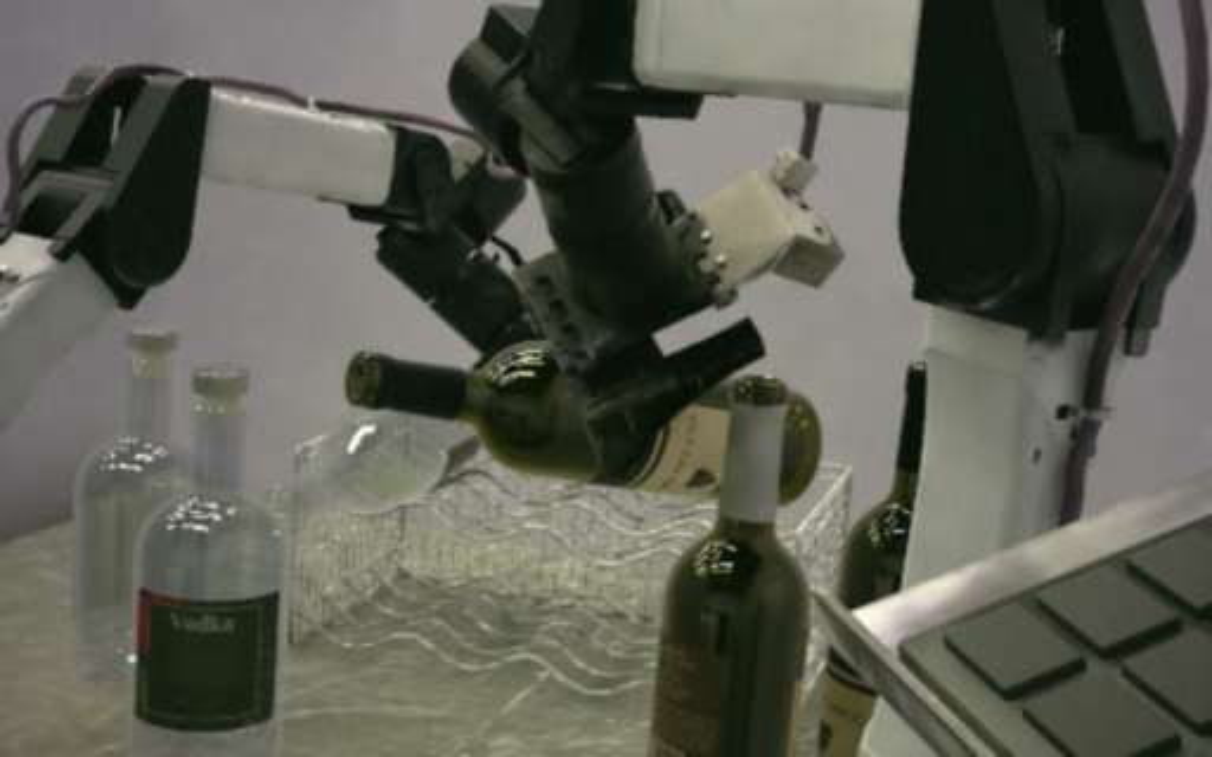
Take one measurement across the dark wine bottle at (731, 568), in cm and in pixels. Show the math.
Physical span ≈ 6.6 cm
Opposite edges: (675, 563), (806, 576)
Span in the image = √((806 − 675)² + (576 − 563)²) = 132 px
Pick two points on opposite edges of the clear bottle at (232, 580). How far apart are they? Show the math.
Physical span ≈ 9.2 cm
Opposite edges: (132, 577), (291, 582)
Span in the image = √((291 − 132)² + (582 − 577)²) = 159 px
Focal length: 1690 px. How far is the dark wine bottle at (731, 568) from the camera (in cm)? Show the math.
Depth = focal length × physical span ÷ span in the image = 1690 × 6.6 ÷ 132 = 84.5 cm
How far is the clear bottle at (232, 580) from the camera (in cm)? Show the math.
Depth = focal length × physical span ÷ span in the image = 1690 × 9.2 ÷ 159 = 97.8 cm
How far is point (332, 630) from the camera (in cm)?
128.0
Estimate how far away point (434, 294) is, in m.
1.237
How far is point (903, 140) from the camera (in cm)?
138.8
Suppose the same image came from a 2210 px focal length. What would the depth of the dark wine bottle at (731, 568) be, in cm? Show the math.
Depth = focal length × physical span ÷ span in the image = 2210 × 6.6 ÷ 132 = 110.5 cm
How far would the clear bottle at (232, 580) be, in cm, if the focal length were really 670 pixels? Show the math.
Depth = focal length × physical span ÷ span in the image = 670 × 9.2 ÷ 159 = 38.8 cm
